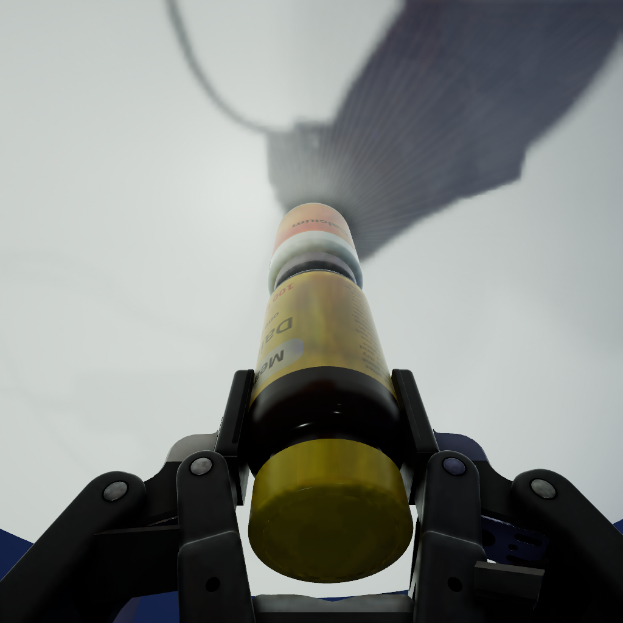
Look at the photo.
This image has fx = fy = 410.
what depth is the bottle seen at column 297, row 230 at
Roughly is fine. Approximately 22 cm.
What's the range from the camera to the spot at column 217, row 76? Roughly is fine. I'd say 24 cm.
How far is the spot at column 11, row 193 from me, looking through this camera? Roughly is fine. That's 27 cm.
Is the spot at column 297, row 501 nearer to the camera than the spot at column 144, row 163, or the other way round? Looks like the spot at column 297, row 501.
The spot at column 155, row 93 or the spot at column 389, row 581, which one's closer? Should be the spot at column 155, row 93.
